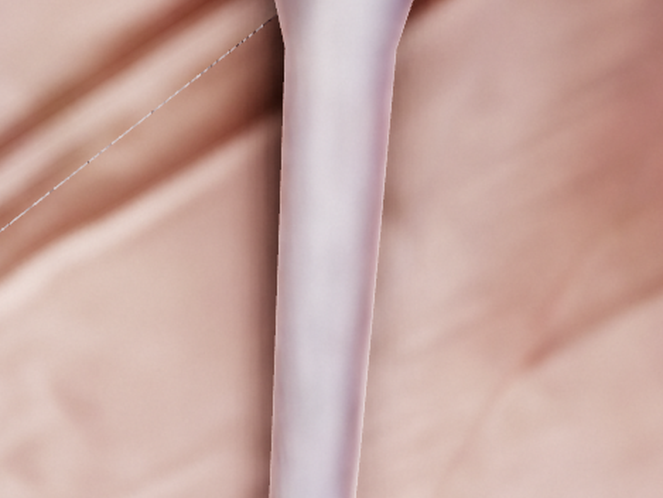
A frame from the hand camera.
In camera coordinates, point (310, 357) has a depth of 95 mm.
In camera coordinates, point (311, 38) has a depth of 83 mm.
In camera coordinates, point (313, 252) has a depth of 91 mm.
In camera coordinates, point (335, 389) has a depth of 97 mm.
In camera coordinates, point (341, 395) has a depth of 98 mm.
In camera coordinates, point (315, 115) has a depth of 86 mm.
